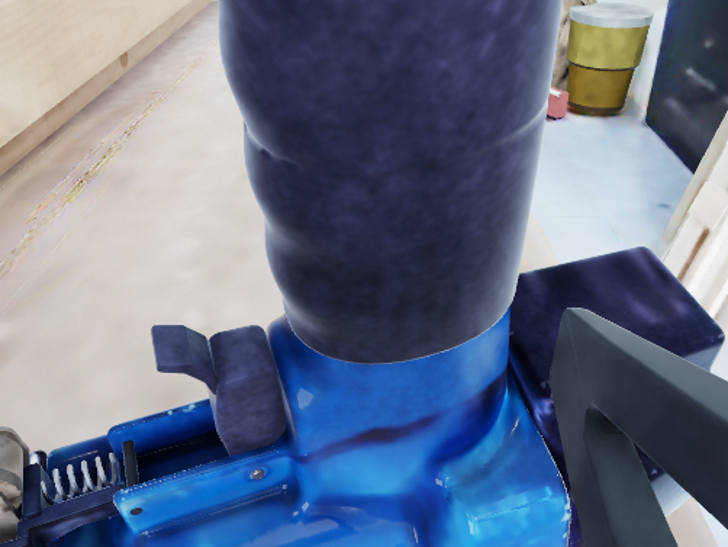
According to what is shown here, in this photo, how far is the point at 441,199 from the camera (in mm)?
115

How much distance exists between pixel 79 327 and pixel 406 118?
0.297 m

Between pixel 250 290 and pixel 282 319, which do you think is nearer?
pixel 282 319

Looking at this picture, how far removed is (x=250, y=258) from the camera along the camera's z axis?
1.361ft

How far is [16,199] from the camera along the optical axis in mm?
475

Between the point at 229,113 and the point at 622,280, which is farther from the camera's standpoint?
the point at 229,113

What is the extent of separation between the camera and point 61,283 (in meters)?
0.389

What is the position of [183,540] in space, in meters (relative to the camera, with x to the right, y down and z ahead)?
(-0.043, 0.064, 0.173)

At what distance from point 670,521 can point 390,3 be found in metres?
0.239

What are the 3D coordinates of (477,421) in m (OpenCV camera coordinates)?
(0.026, 0.034, 0.170)

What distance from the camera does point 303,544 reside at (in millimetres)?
176

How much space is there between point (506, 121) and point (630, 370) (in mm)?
44

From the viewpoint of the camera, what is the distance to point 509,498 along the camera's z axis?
173mm

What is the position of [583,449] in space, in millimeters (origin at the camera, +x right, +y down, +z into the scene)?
(29, 23, 99)

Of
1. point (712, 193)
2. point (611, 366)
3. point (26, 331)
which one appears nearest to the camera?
point (611, 366)

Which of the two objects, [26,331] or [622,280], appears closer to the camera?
[622,280]

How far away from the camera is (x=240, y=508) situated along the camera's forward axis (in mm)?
176

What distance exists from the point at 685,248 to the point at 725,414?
2.000 meters

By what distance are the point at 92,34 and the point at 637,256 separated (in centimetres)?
55.7

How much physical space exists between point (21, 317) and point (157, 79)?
0.408 meters

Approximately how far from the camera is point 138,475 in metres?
0.179

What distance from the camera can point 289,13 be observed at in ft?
0.302

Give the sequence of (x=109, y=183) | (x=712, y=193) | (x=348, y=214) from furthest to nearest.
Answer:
(x=712, y=193), (x=109, y=183), (x=348, y=214)
